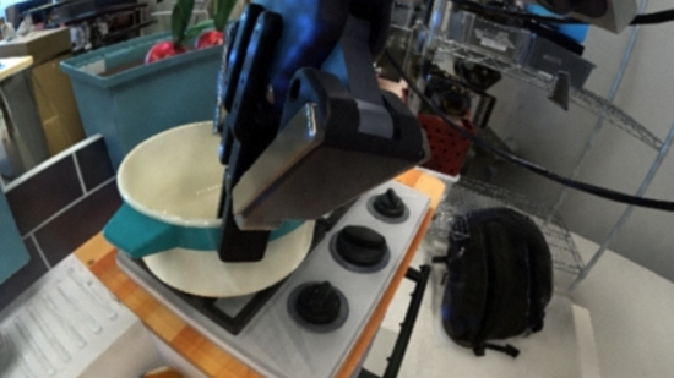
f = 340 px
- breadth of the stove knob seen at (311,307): 1.3 inches
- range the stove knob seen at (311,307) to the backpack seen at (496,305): 32.8 inches
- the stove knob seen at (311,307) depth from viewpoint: 9.8 inches
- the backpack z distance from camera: 34.5 inches
